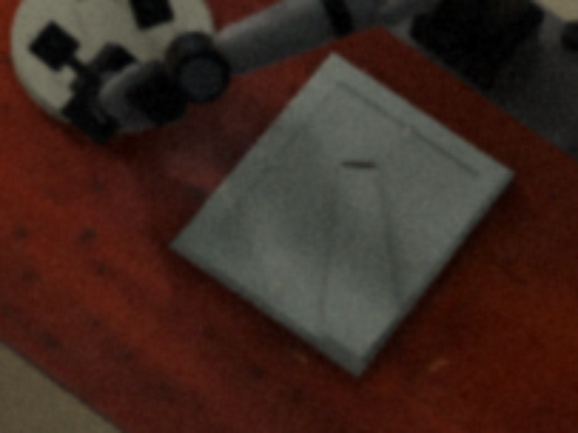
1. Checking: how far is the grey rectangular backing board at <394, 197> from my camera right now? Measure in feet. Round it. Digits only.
8
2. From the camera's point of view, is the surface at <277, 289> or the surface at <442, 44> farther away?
surface at <442, 44>
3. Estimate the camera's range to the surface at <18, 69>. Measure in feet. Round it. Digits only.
8
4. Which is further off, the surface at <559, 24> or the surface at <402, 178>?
surface at <559, 24>
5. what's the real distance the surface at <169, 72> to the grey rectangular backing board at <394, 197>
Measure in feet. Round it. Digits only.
1
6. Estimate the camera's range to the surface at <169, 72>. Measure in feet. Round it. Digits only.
7
